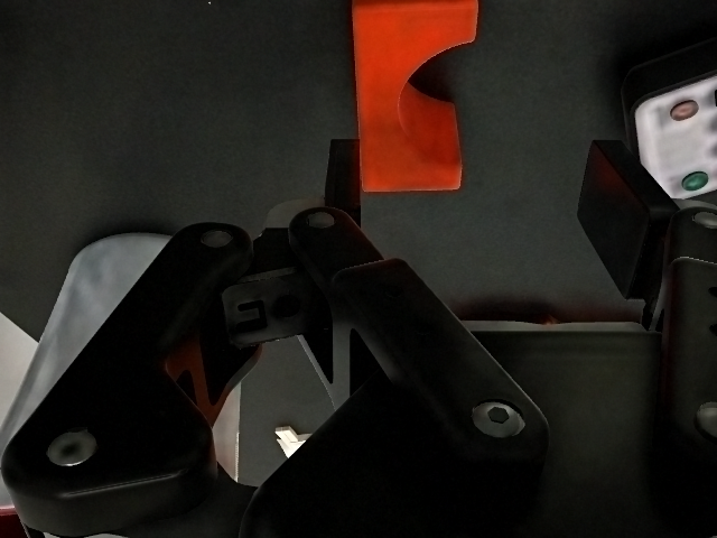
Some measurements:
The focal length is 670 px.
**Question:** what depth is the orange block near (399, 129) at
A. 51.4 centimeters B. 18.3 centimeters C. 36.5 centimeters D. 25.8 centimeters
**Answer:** B. 18.3 centimeters

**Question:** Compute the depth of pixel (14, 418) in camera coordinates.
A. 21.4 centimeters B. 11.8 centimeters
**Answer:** A. 21.4 centimeters

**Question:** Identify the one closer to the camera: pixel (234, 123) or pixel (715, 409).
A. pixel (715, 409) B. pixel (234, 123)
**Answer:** A. pixel (715, 409)

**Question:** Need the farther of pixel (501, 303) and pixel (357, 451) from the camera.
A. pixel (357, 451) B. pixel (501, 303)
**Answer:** B. pixel (501, 303)

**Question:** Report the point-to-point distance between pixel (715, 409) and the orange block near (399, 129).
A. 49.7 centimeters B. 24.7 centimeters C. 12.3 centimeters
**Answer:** C. 12.3 centimeters

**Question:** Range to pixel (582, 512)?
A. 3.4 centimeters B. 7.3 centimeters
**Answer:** B. 7.3 centimeters

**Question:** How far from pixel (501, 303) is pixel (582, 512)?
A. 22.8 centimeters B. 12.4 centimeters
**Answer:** A. 22.8 centimeters

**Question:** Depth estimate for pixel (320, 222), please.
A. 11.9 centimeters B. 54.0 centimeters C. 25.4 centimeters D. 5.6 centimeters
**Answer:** A. 11.9 centimeters

